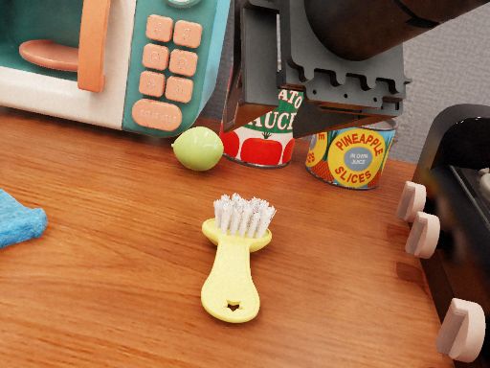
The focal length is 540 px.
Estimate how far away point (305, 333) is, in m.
0.265
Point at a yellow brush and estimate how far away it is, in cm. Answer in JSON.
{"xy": [233, 240], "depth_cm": 31.0}
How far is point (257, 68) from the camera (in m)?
0.285
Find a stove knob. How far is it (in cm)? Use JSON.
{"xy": [455, 338], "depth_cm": 24.2}
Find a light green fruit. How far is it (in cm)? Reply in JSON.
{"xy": [189, 145], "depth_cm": 40.3}
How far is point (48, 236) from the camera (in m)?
0.300
